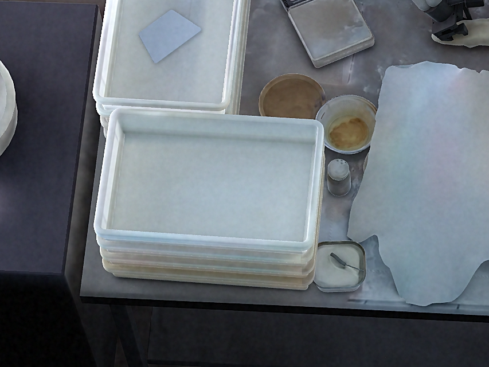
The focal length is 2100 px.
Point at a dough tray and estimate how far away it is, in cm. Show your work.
Pixel: (149, 175)
Opposite edges: (101, 172), (318, 187)
Span in the image = √((318 − 101)² + (187 − 172)²) = 218 px
Actual span ≈ 46.2 cm
Distance = focal length × actual span / span in the image = 2100 × 46.2 / 218 = 445.0 cm
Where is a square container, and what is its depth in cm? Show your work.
Pixel: (353, 253)
Opposite edges: (339, 240), (339, 291)
Span in the image = 291 − 240 = 51 px
Actual span ≈ 11.1 cm
Distance = focal length × actual span / span in the image = 2100 × 11.1 / 51 = 457.1 cm
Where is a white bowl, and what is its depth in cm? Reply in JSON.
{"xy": [330, 106], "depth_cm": 470.0}
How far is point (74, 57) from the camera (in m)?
4.795
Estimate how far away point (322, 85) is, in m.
4.791
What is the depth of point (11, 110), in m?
4.650
